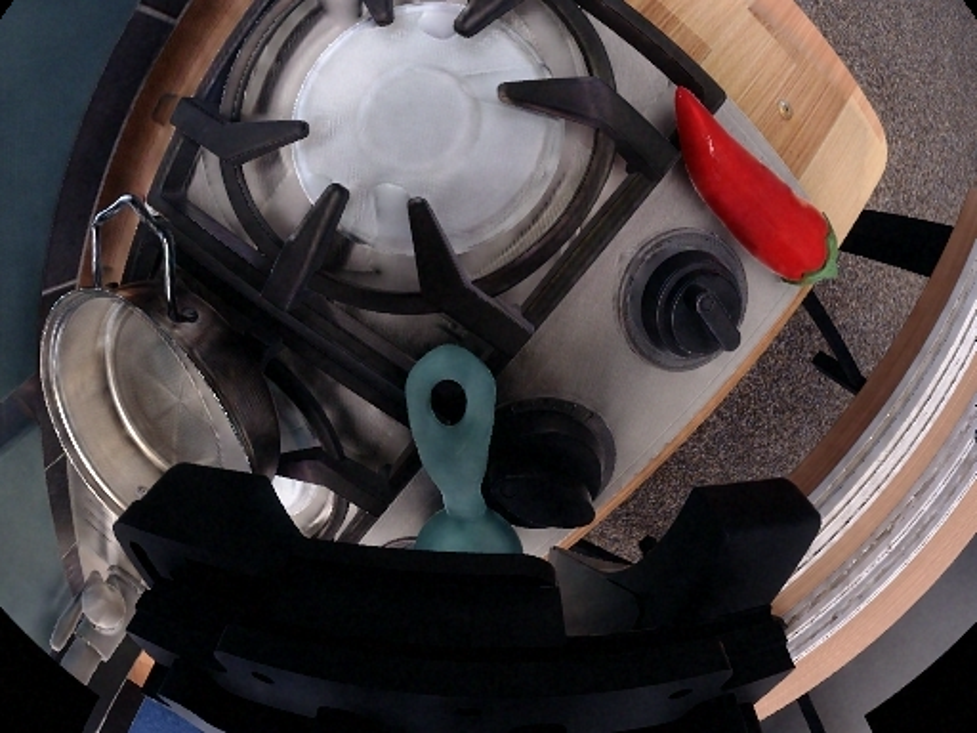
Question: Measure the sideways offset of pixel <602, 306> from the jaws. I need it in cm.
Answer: right by 3.8

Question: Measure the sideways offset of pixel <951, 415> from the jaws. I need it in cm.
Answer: right by 35.2

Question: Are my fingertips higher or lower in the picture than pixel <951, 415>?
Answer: lower

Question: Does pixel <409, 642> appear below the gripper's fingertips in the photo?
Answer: yes

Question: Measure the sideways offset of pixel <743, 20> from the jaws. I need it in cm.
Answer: right by 9.7

